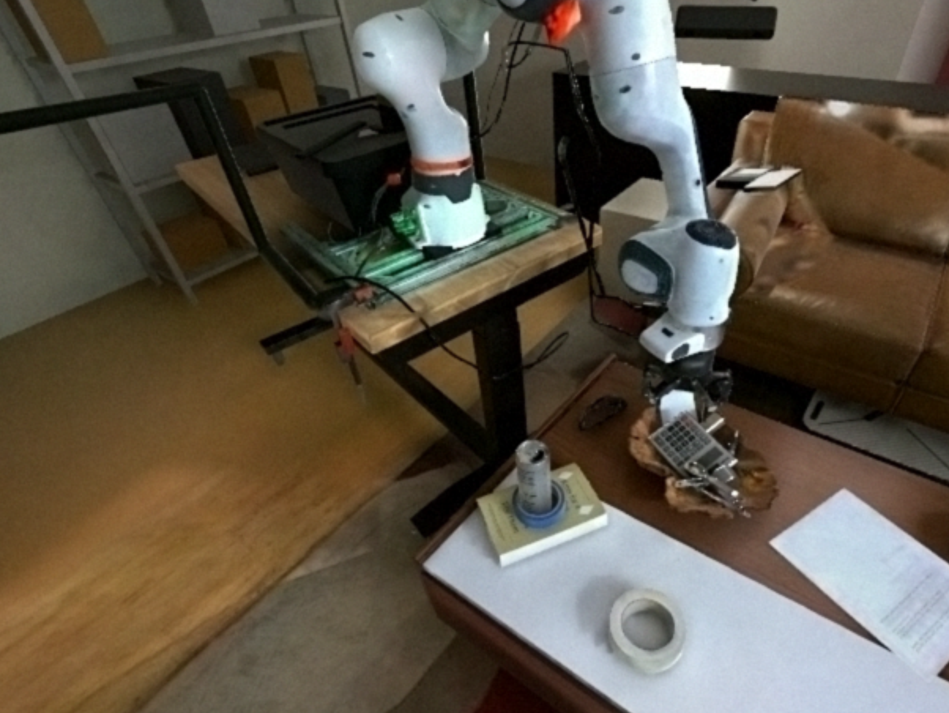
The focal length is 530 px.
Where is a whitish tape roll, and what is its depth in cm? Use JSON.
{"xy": [656, 604], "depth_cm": 83.4}
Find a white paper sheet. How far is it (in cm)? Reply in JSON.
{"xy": [863, 567], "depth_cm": 89.9}
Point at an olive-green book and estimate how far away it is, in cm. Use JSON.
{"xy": [509, 548], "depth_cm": 91.4}
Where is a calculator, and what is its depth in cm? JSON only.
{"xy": [692, 445], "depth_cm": 105.2}
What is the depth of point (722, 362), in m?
1.970
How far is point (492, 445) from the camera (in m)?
1.397
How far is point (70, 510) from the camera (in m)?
1.587
